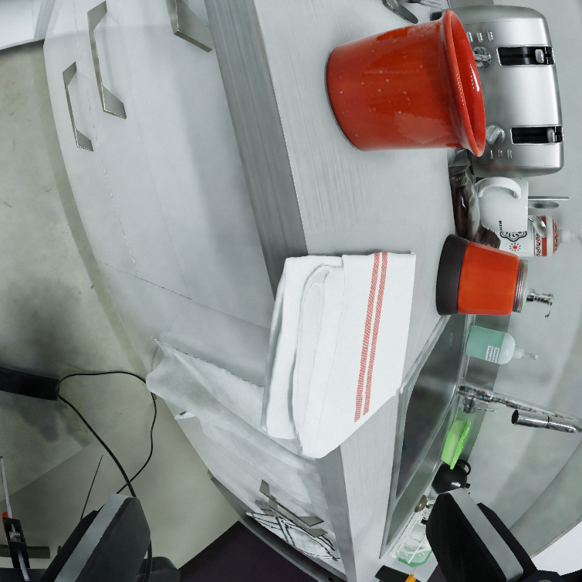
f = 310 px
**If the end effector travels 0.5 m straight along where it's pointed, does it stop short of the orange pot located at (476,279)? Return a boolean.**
False

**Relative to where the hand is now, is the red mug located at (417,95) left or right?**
Right.

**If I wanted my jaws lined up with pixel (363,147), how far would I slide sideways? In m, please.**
0.051 m right.

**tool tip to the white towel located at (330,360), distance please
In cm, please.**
11.9 cm.

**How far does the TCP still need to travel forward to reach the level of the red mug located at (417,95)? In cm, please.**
6.5 cm.

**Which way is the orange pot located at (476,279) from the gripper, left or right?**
Right.

